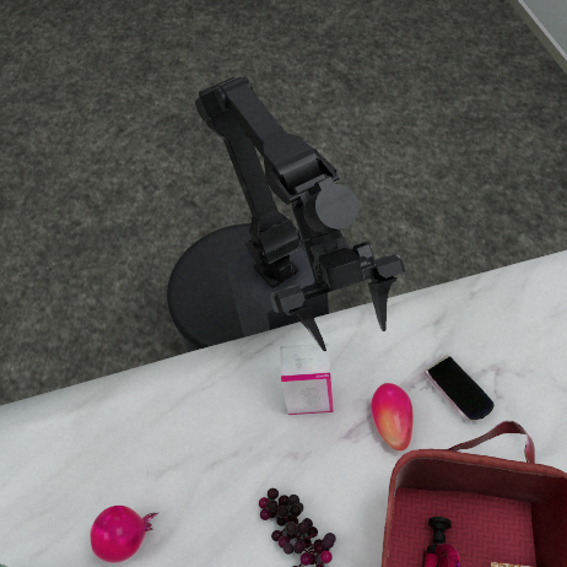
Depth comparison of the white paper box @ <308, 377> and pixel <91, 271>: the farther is pixel <91, 271>.
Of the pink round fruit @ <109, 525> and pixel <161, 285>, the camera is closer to the pink round fruit @ <109, 525>.
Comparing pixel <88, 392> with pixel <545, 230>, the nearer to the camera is pixel <88, 392>.
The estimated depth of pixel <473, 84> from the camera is 267 centimetres.
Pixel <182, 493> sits 113 centimetres from the camera.
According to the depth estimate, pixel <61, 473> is 117 centimetres from the camera.
